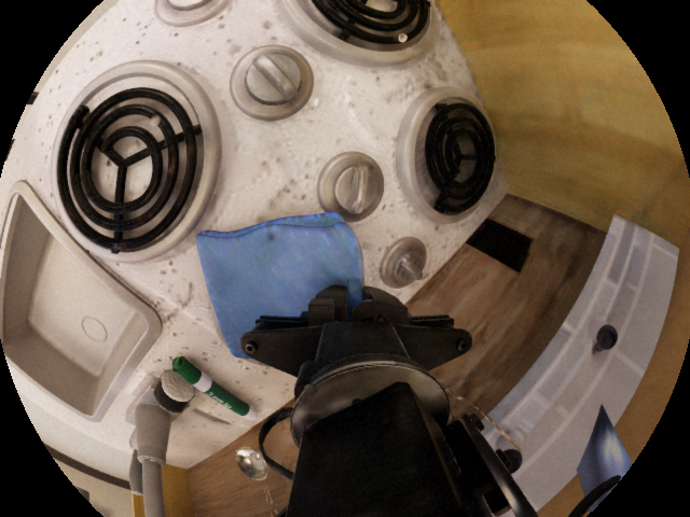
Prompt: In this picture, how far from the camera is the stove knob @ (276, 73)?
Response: 4.1 inches

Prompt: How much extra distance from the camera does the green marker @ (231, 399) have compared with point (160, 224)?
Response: 3.3 inches

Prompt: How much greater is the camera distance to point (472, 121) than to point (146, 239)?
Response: 2.4 inches

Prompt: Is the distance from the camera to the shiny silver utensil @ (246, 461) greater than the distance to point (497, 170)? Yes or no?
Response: no

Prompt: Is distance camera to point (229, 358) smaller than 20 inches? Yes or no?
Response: yes

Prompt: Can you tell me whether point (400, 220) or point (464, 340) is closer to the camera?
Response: point (464, 340)

